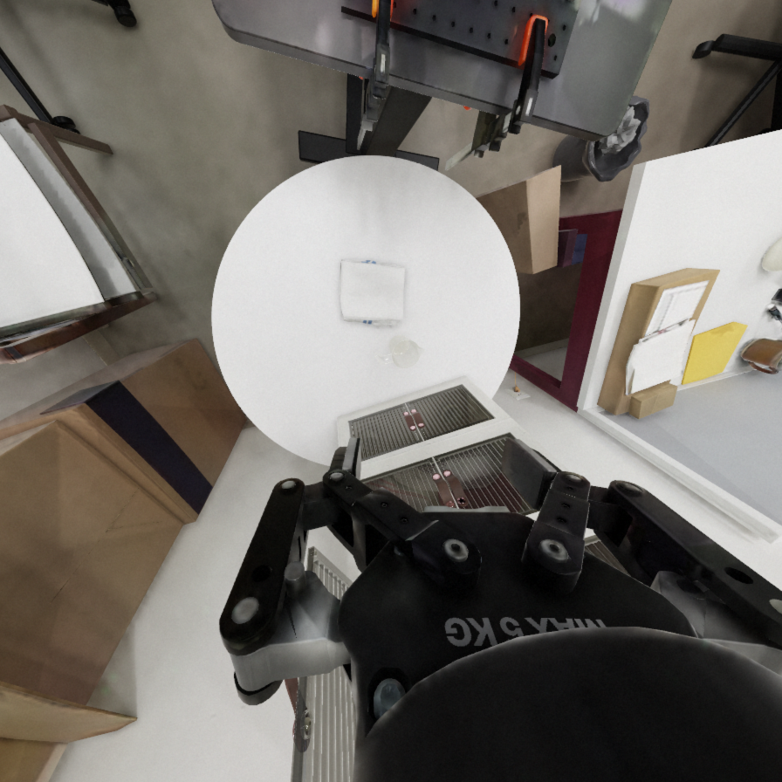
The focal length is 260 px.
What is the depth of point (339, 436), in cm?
79.4
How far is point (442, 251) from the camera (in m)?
0.673
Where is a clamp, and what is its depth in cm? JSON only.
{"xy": [488, 126], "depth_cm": 43.8}
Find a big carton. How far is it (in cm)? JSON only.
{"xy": [130, 409], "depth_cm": 87.5}
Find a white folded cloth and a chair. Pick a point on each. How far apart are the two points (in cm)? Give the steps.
White folded cloth: at (372, 292), depth ≈ 68.1 cm
Chair: at (30, 271), depth ≈ 68.8 cm
Gap in the image plane ≈ 90.6 cm
Depth gap = 68.8 − 68.1 = 0.7 cm
Distance = √(gap in the image plane² + depth gap²) = √(90.6² + 0.7²) = 90.6 cm
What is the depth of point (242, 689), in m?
0.061
